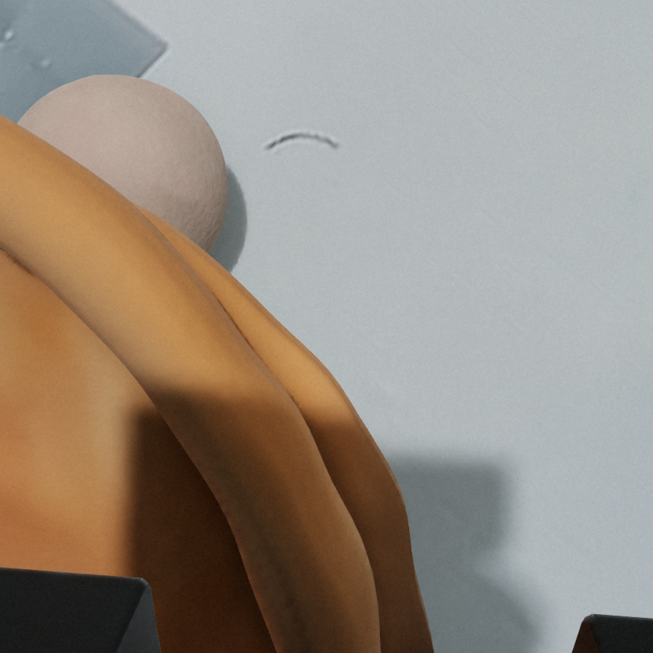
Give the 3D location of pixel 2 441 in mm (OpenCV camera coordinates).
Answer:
(-60, 21, 153)

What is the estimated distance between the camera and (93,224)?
0.11 meters

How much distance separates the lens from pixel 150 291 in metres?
0.11

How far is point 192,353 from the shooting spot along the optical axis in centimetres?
11.0

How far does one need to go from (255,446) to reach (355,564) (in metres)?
0.02

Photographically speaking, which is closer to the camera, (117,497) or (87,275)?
(87,275)

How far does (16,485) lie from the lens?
0.15m

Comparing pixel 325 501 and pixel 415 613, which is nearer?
pixel 325 501

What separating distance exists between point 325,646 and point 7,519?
0.237 ft

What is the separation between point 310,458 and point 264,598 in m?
0.02

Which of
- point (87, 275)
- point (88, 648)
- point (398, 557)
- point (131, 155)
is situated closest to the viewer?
point (88, 648)

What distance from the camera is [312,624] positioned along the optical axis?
112 millimetres

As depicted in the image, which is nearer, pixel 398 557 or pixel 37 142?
pixel 37 142

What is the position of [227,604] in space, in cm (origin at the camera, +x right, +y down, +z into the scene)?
(-1.8, 5.2, 15.5)

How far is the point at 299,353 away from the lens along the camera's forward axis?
0.14 meters

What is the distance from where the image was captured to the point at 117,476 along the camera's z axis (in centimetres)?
15.3

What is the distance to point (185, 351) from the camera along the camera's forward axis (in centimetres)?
10.9

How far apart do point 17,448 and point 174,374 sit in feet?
0.20

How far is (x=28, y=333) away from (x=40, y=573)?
0.11m

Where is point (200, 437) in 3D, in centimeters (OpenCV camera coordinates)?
(-1.7, 1.5, 11.0)

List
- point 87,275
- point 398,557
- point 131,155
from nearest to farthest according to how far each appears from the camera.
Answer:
point 87,275
point 398,557
point 131,155

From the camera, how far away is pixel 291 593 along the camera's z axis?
112mm
